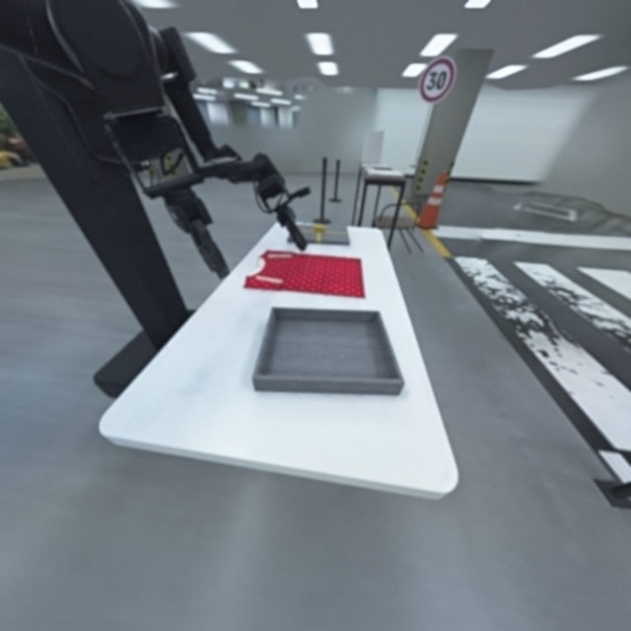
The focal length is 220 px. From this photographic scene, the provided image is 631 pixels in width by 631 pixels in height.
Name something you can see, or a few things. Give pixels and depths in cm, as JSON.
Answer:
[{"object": "lid", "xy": [321, 236], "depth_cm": 106.4}, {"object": "box", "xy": [350, 359], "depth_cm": 49.5}]

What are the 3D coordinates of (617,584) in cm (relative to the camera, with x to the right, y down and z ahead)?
(102.2, 90.9, 74.2)

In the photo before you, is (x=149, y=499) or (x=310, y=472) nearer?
(x=310, y=472)

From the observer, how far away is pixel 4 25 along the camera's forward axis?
0.718 ft

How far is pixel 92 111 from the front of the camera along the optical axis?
534 millimetres

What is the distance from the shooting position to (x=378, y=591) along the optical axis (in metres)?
0.713

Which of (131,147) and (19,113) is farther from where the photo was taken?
(19,113)

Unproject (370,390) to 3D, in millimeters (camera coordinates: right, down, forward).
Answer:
(105, 145, 422)

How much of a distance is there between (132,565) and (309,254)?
4.133 feet

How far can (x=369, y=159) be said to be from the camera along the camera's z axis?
7.346 ft

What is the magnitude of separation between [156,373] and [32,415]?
1.338m

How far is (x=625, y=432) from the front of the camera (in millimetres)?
1142

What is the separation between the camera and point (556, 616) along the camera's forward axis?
2.251 feet

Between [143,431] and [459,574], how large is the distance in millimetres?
1107

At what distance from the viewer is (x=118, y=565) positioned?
2.418 feet

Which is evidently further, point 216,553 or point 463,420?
point 463,420

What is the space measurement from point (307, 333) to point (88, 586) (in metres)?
1.092

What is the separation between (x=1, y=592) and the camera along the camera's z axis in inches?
27.06
